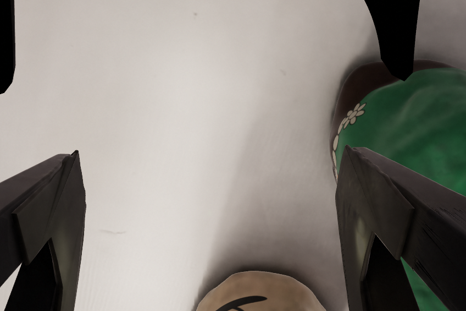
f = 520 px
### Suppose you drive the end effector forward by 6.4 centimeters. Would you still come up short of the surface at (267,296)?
Yes

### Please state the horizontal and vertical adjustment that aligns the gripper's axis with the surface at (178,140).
1.9 centimeters left and 12.8 centimeters down

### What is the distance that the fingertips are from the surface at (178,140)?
24.9 centimeters

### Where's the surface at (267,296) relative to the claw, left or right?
Right

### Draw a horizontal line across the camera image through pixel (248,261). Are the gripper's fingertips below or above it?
Above

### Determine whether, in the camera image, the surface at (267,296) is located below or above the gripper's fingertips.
Below

